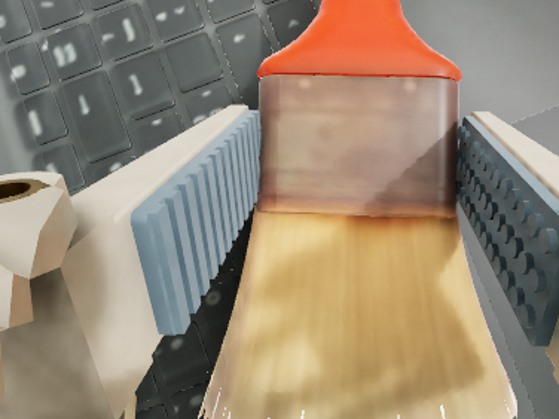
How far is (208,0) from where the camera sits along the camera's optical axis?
140 mm

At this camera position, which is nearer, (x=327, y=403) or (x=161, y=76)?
(x=327, y=403)

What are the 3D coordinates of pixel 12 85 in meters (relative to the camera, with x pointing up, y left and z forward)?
(0.041, 0.085, 0.151)

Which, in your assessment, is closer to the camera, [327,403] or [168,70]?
[327,403]

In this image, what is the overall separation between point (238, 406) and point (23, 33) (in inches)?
5.43

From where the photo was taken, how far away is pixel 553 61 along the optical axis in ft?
0.389

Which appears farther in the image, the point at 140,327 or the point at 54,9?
the point at 54,9

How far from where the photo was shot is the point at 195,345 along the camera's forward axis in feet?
0.438

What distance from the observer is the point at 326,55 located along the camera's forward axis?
3.66 inches

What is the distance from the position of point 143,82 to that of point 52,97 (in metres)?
0.030

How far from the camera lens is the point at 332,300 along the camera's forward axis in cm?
9.1

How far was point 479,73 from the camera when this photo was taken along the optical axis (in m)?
0.123

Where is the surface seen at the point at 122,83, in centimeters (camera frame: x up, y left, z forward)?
(4.1, 4.9, 14.3)

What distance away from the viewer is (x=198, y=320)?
135 mm

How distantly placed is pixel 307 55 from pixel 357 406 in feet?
0.262

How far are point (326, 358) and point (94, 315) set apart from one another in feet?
0.189

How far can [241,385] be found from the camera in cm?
9.4
